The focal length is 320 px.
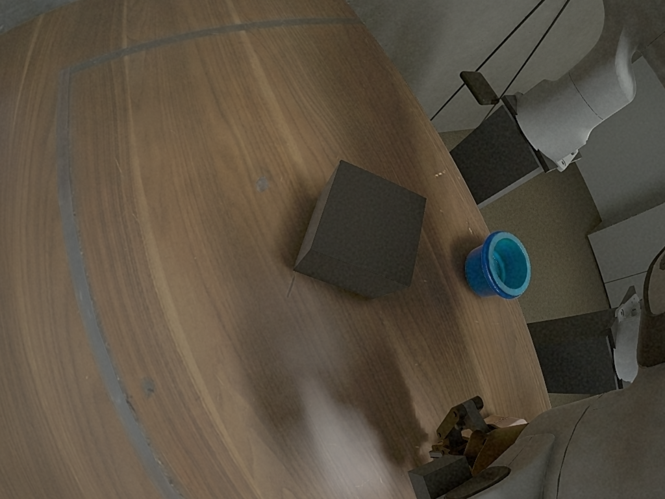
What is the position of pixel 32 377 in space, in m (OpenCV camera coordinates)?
(-0.293, 0.125, 0.197)

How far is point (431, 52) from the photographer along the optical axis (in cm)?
92.6

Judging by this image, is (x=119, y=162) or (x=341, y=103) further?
(x=341, y=103)

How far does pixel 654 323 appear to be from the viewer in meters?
0.082

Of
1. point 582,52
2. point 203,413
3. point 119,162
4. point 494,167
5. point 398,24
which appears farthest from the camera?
point 582,52

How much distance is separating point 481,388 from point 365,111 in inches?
14.99

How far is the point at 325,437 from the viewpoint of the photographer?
0.270 metres

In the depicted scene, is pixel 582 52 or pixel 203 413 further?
pixel 582 52

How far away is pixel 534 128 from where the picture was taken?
0.478 meters

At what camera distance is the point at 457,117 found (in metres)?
1.532

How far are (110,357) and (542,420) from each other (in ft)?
1.089

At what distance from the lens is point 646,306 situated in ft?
0.308

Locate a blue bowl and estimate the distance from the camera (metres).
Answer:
(483,274), 0.333 metres

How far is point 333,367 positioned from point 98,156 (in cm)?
33.7

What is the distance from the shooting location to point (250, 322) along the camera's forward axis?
0.927ft

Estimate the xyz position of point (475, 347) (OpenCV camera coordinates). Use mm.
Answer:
(172, 117, 345)

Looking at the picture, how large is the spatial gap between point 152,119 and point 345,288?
0.287 m

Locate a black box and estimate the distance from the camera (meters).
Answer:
[356, 212], 0.258 meters

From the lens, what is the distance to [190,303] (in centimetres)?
27.1
